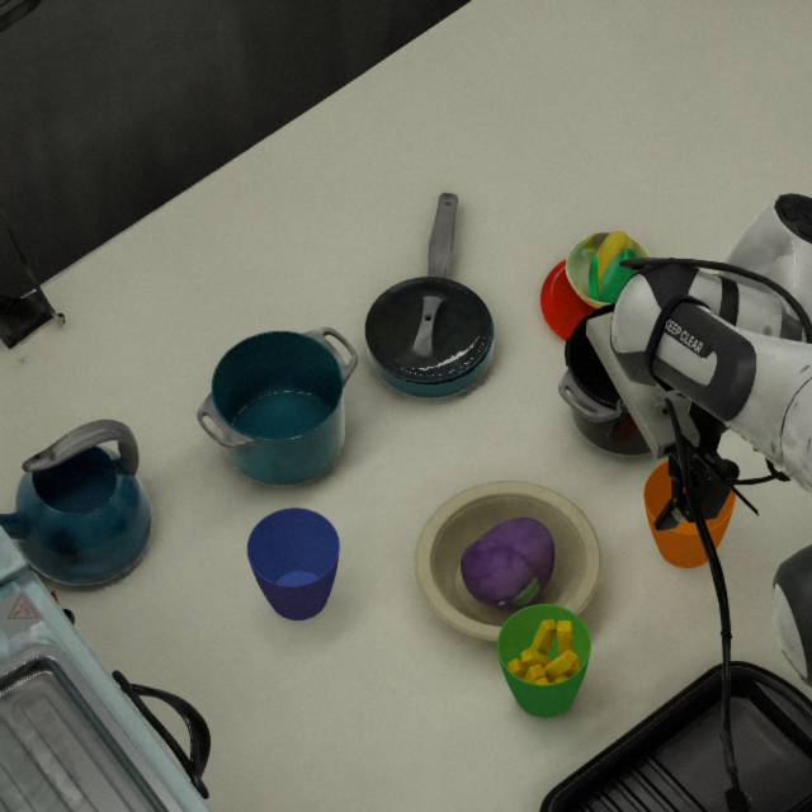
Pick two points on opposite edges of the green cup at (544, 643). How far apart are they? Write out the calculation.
True size ≈ 9.7 cm
Opposite edges: (544, 603), (544, 716)
Size in the image = 716 - 603 = 113 px
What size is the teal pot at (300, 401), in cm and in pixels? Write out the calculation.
True size ≈ 13.2 cm
Opposite edges: (260, 481), (287, 331)
Size in the image = √((287 - 260)² + (481 - 331)²) = 152 px
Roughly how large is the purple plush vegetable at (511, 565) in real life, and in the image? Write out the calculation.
True size ≈ 8.4 cm
Opposite edges: (472, 596), (550, 535)
Size in the image = √((550 - 472)² + (596 - 535)²) = 99 px
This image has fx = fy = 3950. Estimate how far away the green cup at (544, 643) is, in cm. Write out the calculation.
Distance from the camera = focal length × true size / size in the image = 3950 × 9.7 / 113 = 339.1 cm
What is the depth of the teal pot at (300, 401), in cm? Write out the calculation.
Distance from the camera = focal length × true size / size in the image = 3950 × 13.2 / 152 = 343.0 cm
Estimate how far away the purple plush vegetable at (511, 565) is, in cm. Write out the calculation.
Distance from the camera = focal length × true size / size in the image = 3950 × 8.4 / 99 = 335.2 cm
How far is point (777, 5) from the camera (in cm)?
372.7
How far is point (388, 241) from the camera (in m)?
3.570
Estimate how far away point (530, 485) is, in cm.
338.2
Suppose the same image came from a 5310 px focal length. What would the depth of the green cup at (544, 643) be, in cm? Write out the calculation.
Distance from the camera = focal length × true size / size in the image = 5310 × 9.7 / 113 = 455.8 cm
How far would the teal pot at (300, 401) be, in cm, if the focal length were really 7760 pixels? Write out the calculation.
Distance from the camera = focal length × true size / size in the image = 7760 × 13.2 / 152 = 673.9 cm
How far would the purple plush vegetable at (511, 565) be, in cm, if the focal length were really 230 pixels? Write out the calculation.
Distance from the camera = focal length × true size / size in the image = 230 × 8.4 / 99 = 19.5 cm
